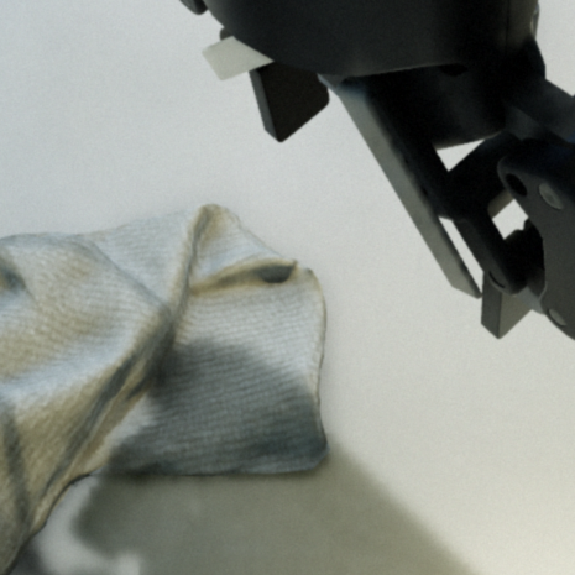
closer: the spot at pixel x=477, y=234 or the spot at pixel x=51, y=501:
spot at pixel x=477, y=234
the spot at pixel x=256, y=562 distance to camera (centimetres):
41.5
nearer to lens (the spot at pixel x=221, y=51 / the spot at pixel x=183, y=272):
spot at pixel x=221, y=51
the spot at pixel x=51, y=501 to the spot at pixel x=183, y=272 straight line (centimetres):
10.8
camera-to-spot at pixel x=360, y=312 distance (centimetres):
47.4
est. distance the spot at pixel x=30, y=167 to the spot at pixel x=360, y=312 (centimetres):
18.2
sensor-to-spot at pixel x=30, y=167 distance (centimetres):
53.7
